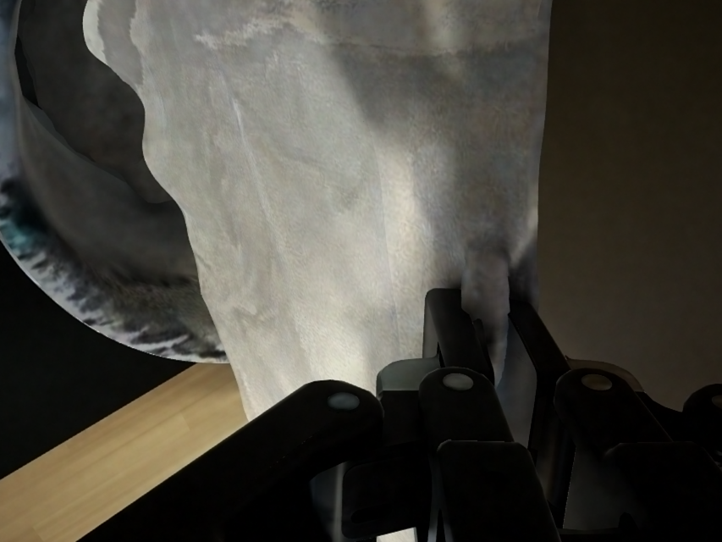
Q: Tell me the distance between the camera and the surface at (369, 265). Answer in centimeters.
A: 19.8
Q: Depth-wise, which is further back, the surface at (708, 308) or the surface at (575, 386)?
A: surface at (708, 308)
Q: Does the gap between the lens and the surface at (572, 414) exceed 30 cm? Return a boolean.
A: false
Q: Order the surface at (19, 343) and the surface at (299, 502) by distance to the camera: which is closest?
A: surface at (299, 502)
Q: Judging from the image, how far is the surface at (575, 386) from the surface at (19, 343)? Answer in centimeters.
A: 60.4
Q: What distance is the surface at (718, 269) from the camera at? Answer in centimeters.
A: 46.4
